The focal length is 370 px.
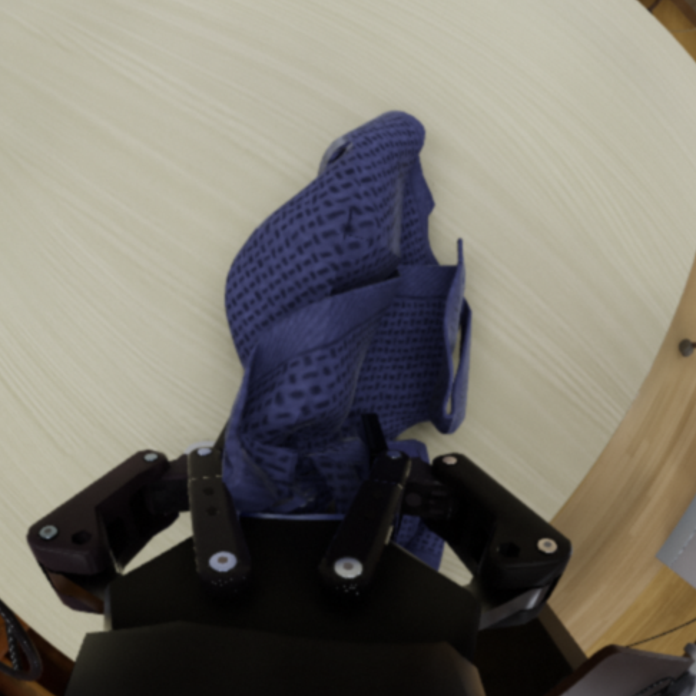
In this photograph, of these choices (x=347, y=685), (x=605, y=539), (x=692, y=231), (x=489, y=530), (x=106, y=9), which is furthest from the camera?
(x=605, y=539)

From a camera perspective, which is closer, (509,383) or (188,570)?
(188,570)

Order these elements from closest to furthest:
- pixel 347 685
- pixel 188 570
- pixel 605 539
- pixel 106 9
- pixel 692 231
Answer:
pixel 347 685 → pixel 188 570 → pixel 106 9 → pixel 692 231 → pixel 605 539

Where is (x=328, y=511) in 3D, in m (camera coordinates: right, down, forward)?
(-0.010, 0.095, 0.199)

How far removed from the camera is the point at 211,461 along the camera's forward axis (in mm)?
111

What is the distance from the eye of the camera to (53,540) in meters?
0.061

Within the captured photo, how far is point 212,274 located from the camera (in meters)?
0.181

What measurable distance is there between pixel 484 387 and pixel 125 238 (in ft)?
0.719

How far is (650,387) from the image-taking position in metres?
0.982

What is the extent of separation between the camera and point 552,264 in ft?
0.624

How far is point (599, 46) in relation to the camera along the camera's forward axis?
0.175m

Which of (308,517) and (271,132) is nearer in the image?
(308,517)

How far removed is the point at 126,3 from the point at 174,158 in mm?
166

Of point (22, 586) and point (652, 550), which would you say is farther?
point (652, 550)

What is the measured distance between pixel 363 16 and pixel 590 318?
0.239m

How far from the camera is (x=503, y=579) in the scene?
6.9 cm

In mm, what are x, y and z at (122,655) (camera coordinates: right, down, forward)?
(-28, 42, 30)

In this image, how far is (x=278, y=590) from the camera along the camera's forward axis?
6.6cm

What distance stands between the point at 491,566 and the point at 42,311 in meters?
0.260

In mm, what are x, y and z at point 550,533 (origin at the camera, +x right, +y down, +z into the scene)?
(52, 48, 77)

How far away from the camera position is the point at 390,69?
0.172m

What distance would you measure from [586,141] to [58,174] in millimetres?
351

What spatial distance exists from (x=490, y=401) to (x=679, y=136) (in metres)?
0.288
